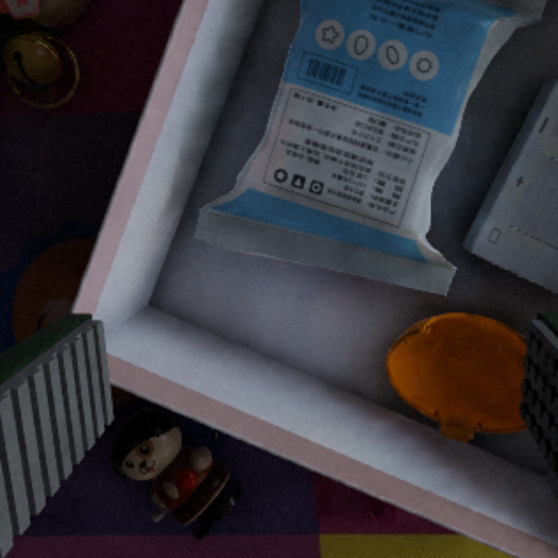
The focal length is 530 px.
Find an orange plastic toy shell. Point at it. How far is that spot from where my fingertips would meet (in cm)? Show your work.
Where the fingertips would meet: at (318, 344), depth ≈ 12.0 cm
Orange plastic toy shell: at (449, 373), depth ≈ 22.9 cm
Forward = object depth - fingertip depth = 22.9 - 12.0 = 10.9 cm
Right of the fingertips ≈ 5.0 cm
Down from the fingertips ≈ 3.3 cm
Total distance = sqrt(forward^2 + right^2 + down^2) = sqrt(10.9^2 + 5.0^2 + 3.3^2) = 12.4 cm
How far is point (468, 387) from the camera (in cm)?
22.6
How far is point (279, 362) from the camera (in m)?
0.235
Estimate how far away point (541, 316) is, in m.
0.104
